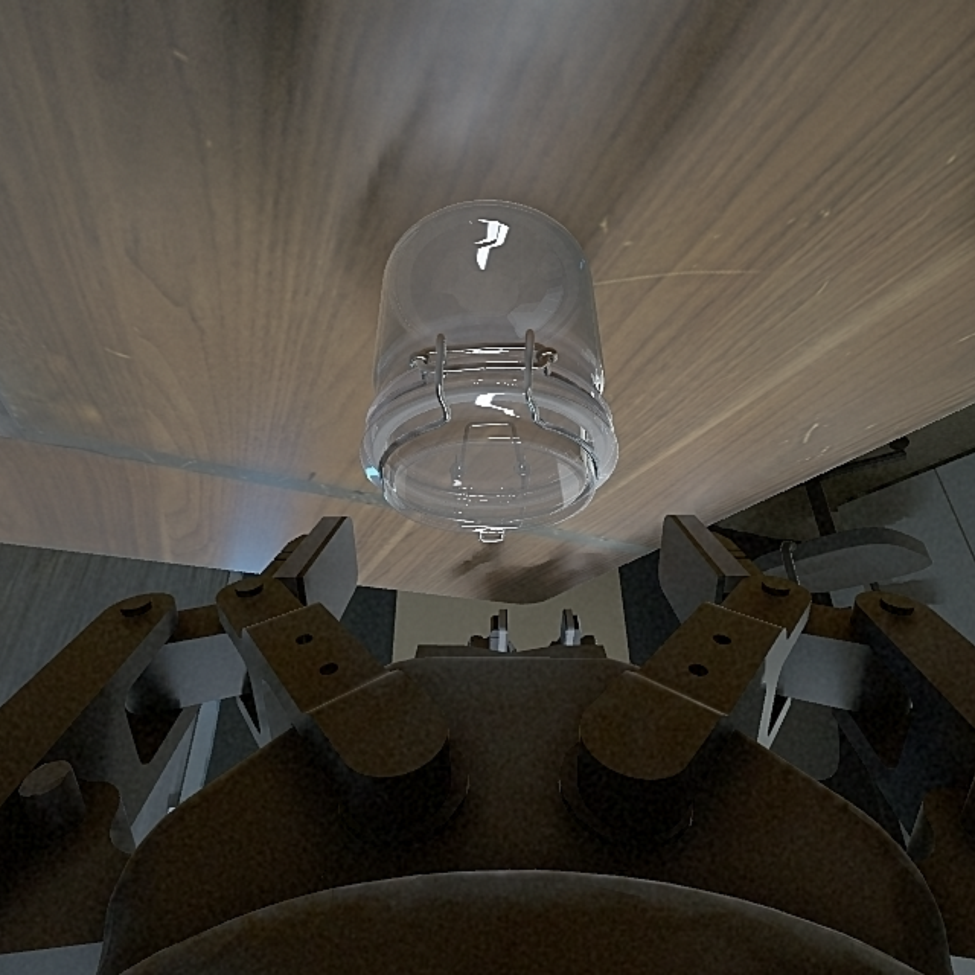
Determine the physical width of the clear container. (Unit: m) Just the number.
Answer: 0.072
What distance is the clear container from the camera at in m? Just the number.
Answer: 0.136
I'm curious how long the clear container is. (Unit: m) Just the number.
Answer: 0.112
